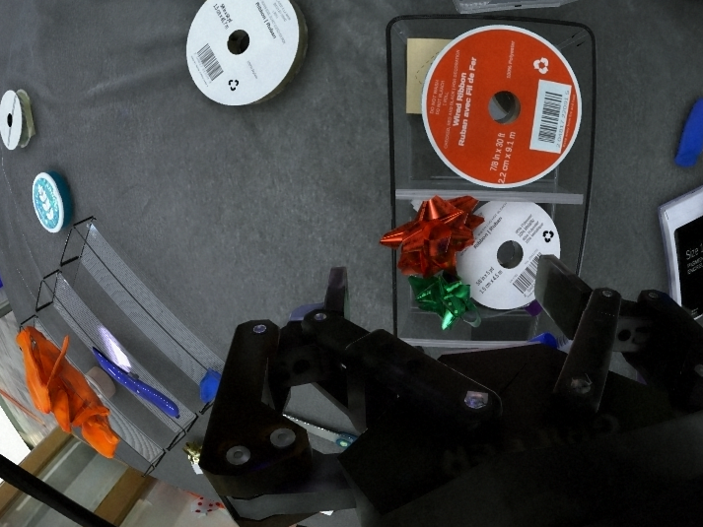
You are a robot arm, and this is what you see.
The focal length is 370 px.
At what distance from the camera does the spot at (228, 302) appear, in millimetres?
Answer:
That's 365mm.
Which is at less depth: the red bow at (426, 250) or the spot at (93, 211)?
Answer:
The red bow at (426, 250) is nearer.
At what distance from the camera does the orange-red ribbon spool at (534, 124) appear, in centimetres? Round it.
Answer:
19cm or so.
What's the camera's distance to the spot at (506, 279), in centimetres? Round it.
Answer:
About 25cm.
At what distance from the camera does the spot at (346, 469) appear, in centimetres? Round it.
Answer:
That's 7cm.
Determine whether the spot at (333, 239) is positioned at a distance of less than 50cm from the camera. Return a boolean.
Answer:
True
